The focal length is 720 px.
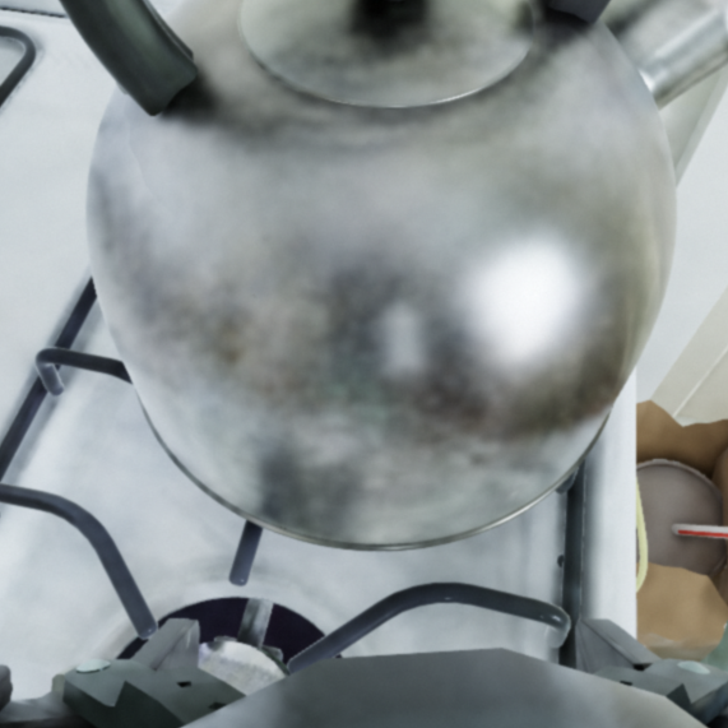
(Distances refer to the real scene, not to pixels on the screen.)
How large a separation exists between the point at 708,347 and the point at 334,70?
932 millimetres

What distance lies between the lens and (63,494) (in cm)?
30.3

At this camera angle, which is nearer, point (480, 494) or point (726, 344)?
point (480, 494)

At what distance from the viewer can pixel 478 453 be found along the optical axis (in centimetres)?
18.7

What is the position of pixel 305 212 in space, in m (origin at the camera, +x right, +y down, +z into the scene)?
(-0.013, -0.033, 0.156)

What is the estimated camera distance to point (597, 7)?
0.186m

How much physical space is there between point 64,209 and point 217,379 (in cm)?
22.9

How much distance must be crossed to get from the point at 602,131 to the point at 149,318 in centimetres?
12.0

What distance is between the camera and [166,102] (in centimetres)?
17.2

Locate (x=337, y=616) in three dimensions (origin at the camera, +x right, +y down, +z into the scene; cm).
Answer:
(-1.0, 9.5, 27.5)

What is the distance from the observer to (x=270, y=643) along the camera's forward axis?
32.5 centimetres

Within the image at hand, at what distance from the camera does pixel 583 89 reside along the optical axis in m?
0.172

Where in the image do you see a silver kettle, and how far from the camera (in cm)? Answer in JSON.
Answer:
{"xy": [411, 408], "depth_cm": 17.1}

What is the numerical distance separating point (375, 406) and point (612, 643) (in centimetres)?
7.0

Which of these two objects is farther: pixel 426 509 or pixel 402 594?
pixel 402 594

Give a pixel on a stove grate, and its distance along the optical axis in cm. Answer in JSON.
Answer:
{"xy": [96, 533], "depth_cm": 24.0}

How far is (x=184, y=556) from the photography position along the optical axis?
28.9 centimetres

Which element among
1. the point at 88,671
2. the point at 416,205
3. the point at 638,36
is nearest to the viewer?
the point at 88,671

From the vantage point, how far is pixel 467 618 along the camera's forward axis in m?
0.277
